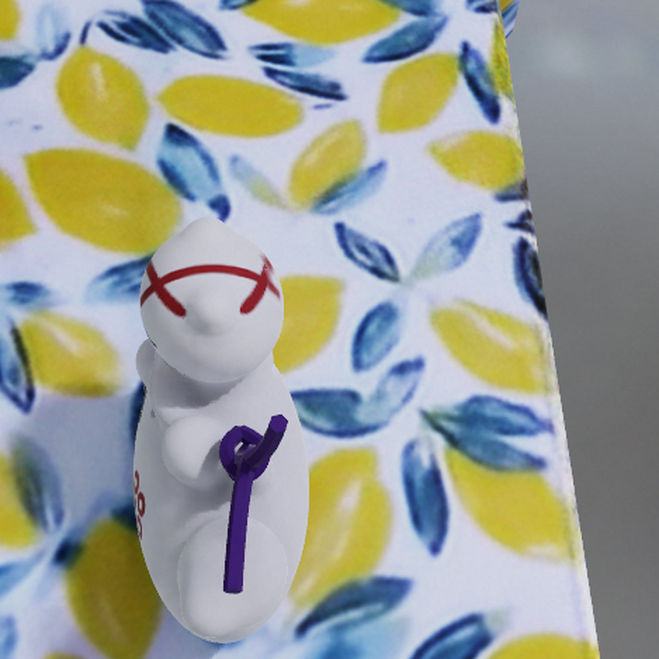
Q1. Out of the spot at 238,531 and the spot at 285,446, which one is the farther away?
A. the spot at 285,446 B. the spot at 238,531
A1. A. the spot at 285,446

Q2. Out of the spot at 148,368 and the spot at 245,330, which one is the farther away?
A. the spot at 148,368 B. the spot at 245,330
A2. A. the spot at 148,368

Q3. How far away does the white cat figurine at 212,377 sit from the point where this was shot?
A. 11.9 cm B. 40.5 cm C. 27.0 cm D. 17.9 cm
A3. C. 27.0 cm

